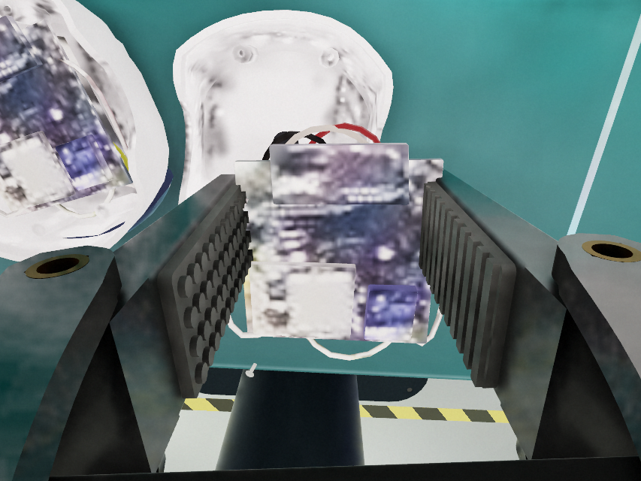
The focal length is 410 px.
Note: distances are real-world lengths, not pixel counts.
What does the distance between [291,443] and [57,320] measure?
0.377 meters

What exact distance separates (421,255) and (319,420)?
13.64 inches

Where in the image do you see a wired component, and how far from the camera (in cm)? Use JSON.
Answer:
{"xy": [316, 245], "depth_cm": 10.4}

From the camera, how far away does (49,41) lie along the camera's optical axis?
0.411ft

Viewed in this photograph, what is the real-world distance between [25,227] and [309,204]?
127 mm

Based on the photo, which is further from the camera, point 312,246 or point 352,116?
point 352,116

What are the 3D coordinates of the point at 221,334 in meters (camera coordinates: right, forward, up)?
(-0.018, 0.075, -0.017)

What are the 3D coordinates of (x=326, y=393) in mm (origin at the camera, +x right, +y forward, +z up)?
(7, 436, -164)

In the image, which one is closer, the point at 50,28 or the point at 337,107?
the point at 50,28

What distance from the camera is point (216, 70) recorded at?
14.8cm

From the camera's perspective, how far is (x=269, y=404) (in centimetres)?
41.5

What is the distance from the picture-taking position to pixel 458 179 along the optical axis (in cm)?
9.4

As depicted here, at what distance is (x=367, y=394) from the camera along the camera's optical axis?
34.08 inches

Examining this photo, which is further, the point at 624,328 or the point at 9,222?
the point at 9,222

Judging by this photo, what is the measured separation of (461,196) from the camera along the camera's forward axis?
8.1cm

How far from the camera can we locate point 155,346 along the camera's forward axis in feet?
0.178

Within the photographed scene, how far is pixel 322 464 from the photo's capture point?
35.6 centimetres

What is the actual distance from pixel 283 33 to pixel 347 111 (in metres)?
0.036
